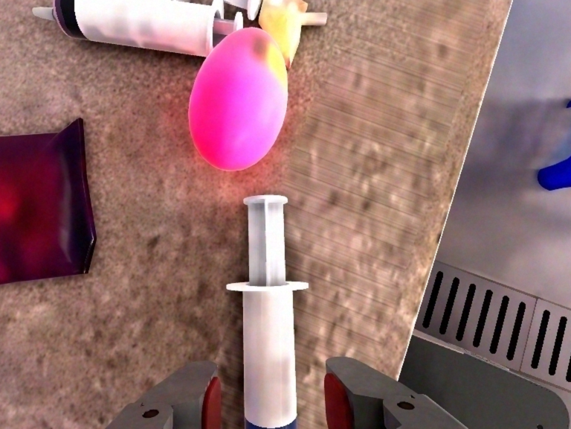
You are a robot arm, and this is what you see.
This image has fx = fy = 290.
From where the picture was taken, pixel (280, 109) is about 17.6 cm away.
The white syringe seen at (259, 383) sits 16.5 cm from the camera.
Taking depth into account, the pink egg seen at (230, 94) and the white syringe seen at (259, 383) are 16.5 cm apart.
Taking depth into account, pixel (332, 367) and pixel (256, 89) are 15.7 cm apart.
